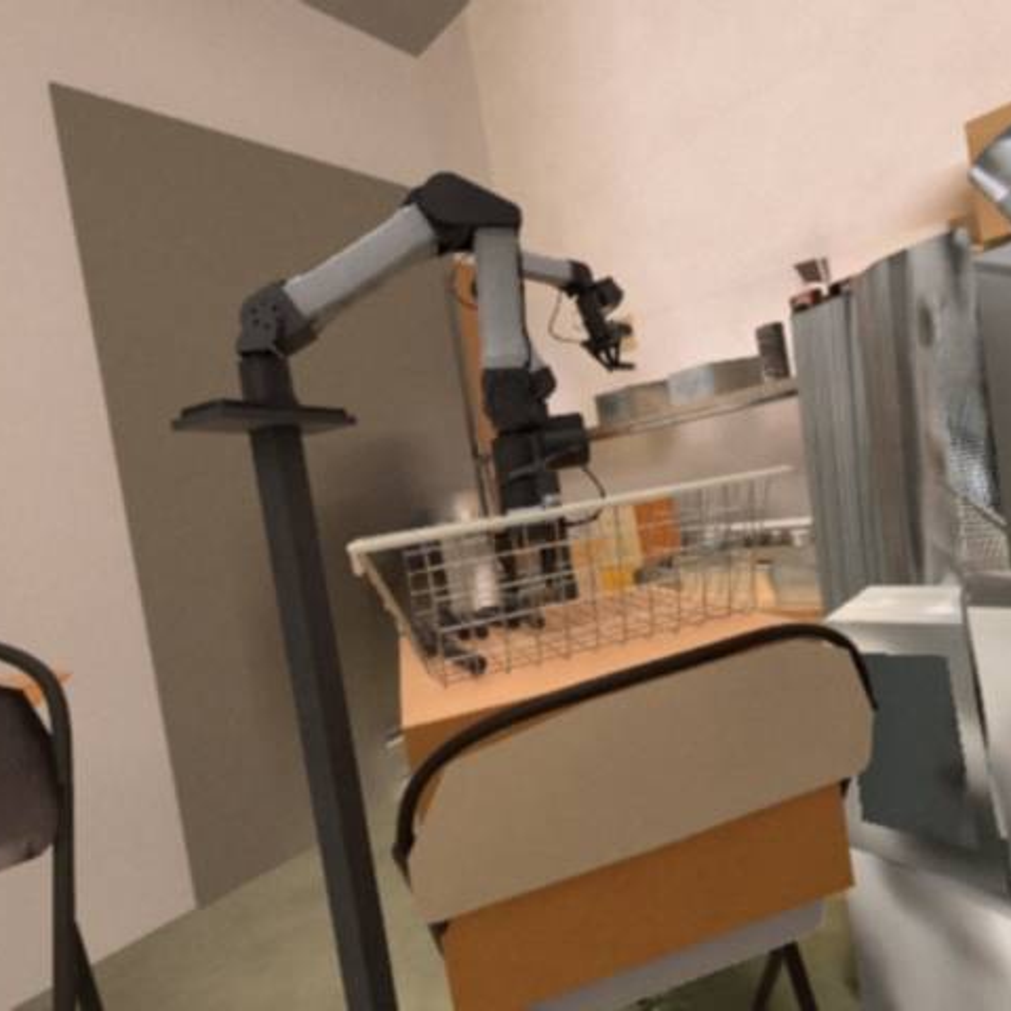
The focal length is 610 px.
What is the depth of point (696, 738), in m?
0.488
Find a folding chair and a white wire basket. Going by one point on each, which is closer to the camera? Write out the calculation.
Folding chair: at (611, 788), depth ≈ 48.2 cm
White wire basket: at (586, 506), depth ≈ 60.6 cm
Depths: 48.2 < 60.6
Closer to the camera: folding chair
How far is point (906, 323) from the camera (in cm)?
78.8
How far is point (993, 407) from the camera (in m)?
0.864
